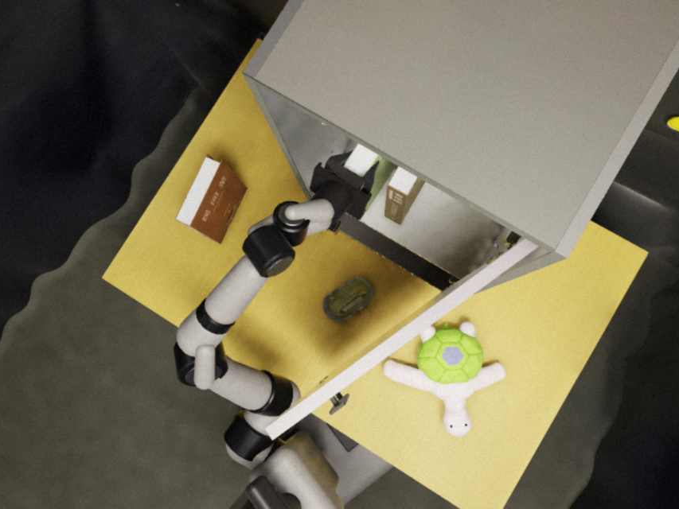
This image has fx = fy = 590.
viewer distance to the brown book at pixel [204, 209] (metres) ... 1.4
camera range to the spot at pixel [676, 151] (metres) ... 1.4
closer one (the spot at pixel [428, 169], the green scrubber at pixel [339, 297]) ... spot at pixel [428, 169]
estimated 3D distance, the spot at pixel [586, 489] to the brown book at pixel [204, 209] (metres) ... 1.7
